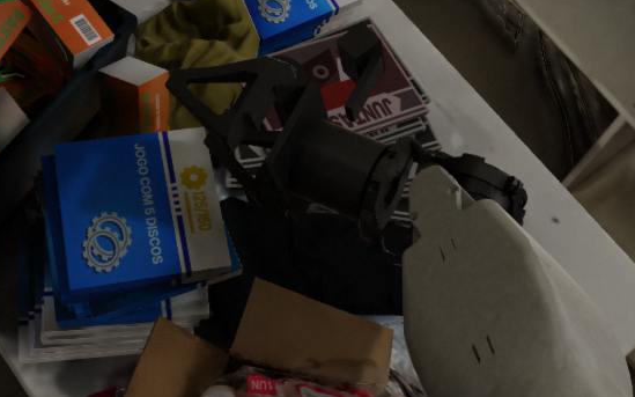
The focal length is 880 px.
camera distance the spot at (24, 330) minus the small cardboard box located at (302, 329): 14.1 centimeters
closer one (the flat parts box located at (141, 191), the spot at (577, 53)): the flat parts box located at (141, 191)
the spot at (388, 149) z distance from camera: 58.7 centimeters
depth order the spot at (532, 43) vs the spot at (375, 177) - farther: the spot at (532, 43)
